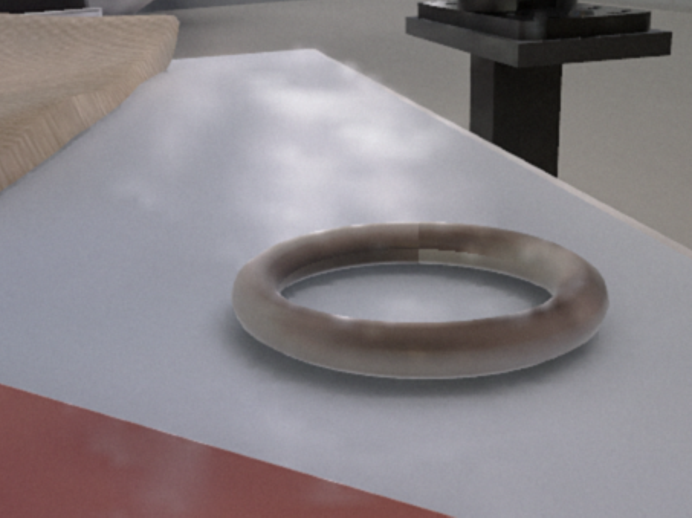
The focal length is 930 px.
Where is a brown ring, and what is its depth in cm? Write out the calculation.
Pixel: (561, 317)
Endpoints: (232, 300), (609, 300)
Size in pixels = 609 - 232 = 377 px
Physical size ≈ 7.0 cm
Distance from the camera = focal length × physical size / size in pixels = 930 × 7.0 / 377 = 17.3 cm
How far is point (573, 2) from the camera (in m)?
0.544
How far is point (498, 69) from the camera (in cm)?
55.7
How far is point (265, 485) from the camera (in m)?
0.109
